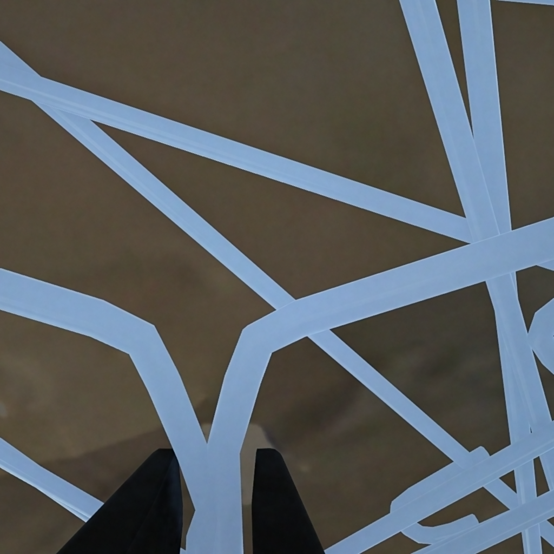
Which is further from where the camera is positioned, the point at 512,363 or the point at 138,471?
the point at 512,363

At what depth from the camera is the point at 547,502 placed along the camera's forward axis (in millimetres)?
125

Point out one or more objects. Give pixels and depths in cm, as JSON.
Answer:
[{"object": "light blue looped strip", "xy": [404, 515], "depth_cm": 14.2}]

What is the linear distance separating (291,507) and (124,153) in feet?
0.242

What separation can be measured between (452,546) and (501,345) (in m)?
0.048

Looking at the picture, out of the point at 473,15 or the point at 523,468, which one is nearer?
the point at 473,15

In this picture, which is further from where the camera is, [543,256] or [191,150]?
[191,150]

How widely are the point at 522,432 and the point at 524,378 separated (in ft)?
0.067

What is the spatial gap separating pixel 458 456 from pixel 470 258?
10.0cm

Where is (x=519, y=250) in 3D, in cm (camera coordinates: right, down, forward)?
(2.6, -0.3, 6.6)

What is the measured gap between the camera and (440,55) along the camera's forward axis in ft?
0.289

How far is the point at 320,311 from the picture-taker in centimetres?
6.9

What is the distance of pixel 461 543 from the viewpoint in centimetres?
13.5

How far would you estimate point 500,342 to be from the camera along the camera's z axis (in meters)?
0.124

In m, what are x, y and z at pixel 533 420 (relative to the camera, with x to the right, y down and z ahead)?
(0.054, 0.030, 0.129)

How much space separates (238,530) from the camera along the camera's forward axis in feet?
0.285

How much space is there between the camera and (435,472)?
15.9 cm

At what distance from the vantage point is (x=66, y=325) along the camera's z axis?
0.230ft
